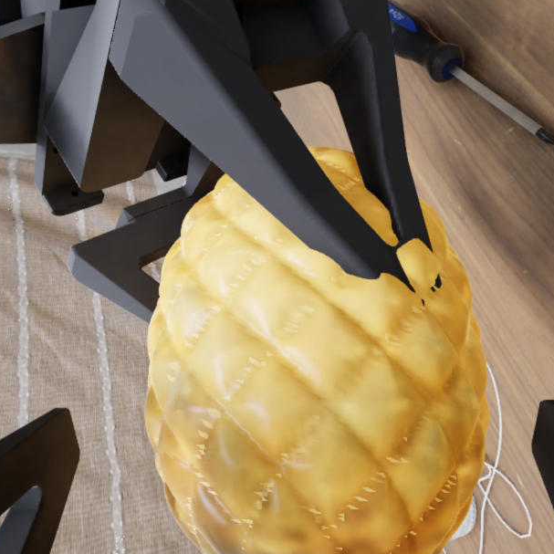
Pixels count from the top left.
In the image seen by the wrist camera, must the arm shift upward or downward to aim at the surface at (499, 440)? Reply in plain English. For pointing at the surface at (499, 440), the required shift in the wrist image is down.
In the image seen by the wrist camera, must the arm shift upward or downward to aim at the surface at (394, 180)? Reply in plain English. For pointing at the surface at (394, 180), the required shift in the wrist image is up.
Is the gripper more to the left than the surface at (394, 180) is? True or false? True
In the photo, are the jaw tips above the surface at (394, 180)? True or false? False.
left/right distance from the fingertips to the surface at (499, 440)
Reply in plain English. To be in line with the surface at (499, 440), the fingertips should slide 13.6 cm right.
